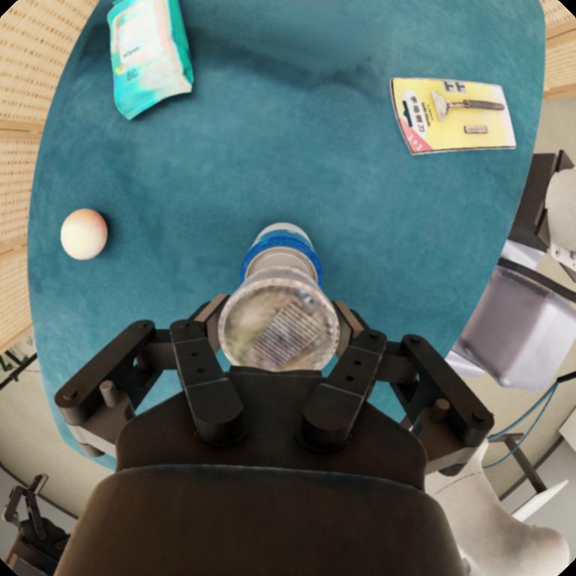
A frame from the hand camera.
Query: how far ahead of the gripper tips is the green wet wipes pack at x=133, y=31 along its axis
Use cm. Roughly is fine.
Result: 13 centimetres
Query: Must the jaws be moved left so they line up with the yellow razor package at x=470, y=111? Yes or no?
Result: No
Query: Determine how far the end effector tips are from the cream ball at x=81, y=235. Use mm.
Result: 257 millimetres
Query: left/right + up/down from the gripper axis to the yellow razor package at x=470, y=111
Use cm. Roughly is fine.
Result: Right: 24 centimetres / up: 20 centimetres
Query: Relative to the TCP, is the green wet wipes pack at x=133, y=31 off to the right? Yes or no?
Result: No
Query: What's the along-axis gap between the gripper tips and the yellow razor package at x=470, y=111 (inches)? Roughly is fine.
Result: 7 inches
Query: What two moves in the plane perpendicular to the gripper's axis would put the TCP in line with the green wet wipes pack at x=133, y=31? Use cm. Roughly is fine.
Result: Left: 17 centimetres / up: 28 centimetres
